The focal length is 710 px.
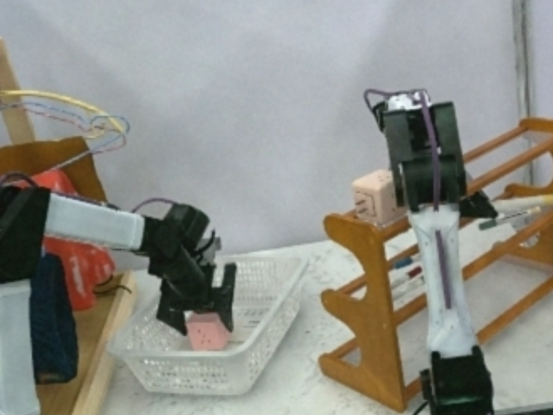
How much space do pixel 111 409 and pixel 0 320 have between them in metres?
0.351

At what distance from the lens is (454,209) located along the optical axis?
0.868 meters

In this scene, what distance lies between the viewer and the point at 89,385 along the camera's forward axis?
119.9 centimetres

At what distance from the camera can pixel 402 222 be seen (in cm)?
95.9

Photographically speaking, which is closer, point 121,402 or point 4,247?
point 4,247

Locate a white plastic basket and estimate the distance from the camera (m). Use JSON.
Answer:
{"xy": [237, 373], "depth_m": 1.137}

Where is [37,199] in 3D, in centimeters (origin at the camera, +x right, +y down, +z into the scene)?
(-30.2, -0.9, 94.8)

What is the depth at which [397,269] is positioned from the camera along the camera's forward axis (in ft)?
3.701

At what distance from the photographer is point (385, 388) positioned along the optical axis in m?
1.036

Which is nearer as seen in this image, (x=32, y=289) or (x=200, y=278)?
(x=32, y=289)

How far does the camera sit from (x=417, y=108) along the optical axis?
0.911 m

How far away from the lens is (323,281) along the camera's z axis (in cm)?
148.9

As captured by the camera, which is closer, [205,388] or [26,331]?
[26,331]

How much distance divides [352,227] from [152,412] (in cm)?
49.0

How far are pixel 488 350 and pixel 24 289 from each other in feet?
2.328

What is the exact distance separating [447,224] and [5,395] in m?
0.606

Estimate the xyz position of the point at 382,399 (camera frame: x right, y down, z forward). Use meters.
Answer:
(0.163, 0.292, 1.053)

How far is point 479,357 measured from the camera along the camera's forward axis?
86.4 cm
